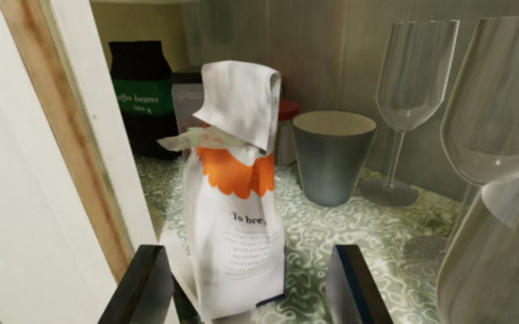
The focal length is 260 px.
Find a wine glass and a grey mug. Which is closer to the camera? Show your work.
Wine glass: at (401, 88), depth ≈ 26.3 cm
Grey mug: at (342, 133), depth ≈ 34.8 cm
Depths: 26.3 < 34.8
Answer: wine glass
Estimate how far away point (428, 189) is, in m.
0.348
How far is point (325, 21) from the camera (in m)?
0.384
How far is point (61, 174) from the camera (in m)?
0.199
